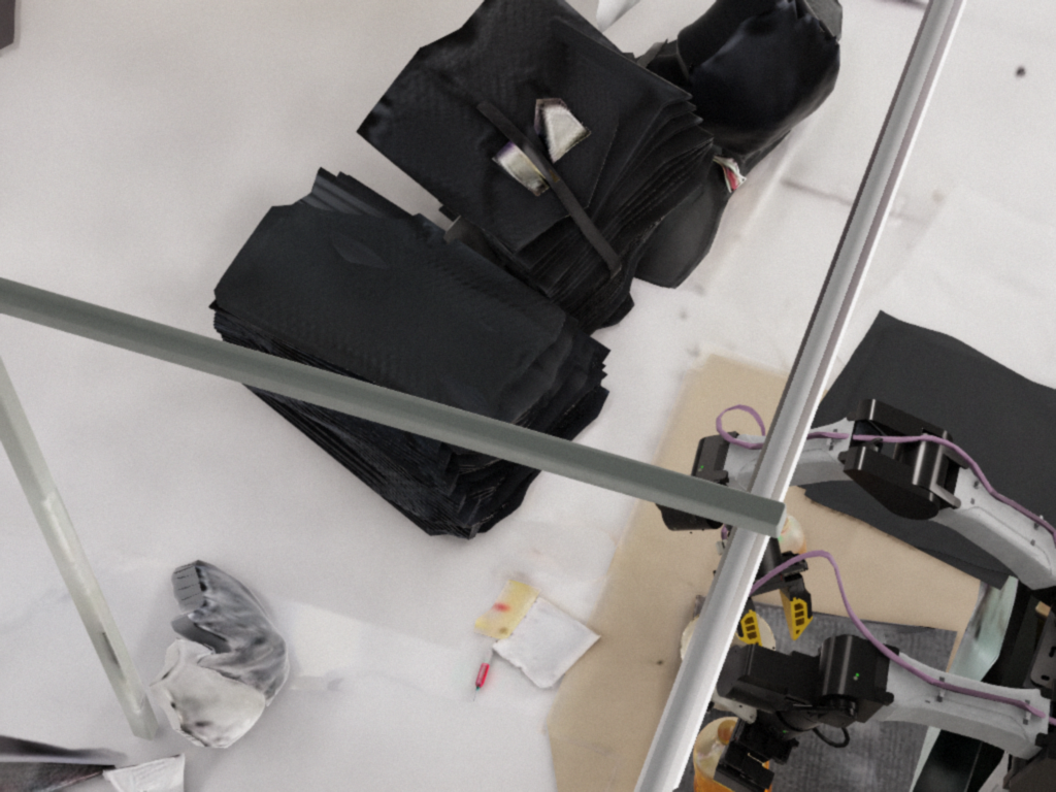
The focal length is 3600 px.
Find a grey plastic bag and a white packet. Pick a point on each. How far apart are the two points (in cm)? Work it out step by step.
Grey plastic bag: pixel (236, 636), depth ≈ 432.1 cm
White packet: pixel (532, 640), depth ≈ 440.1 cm
Gap across the image ≈ 35.5 cm
Depth gap = 440.1 - 432.1 = 8.0 cm
Total distance = √(gap across the image² + depth gap²) = √(35.5² + 8.0²) = 36.4 cm
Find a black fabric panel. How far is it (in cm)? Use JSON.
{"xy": [844, 390], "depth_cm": 454.0}
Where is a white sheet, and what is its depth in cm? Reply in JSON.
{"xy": [977, 300], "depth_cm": 459.3}
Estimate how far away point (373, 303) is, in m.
4.437
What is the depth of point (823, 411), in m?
4.527
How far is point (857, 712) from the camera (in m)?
3.677
